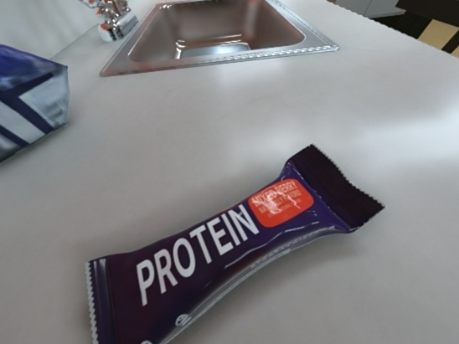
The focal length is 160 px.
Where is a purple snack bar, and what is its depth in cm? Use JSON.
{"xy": [126, 318], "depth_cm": 6.3}
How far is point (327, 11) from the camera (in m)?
0.345
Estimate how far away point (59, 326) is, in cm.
7.9
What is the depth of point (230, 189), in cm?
11.5
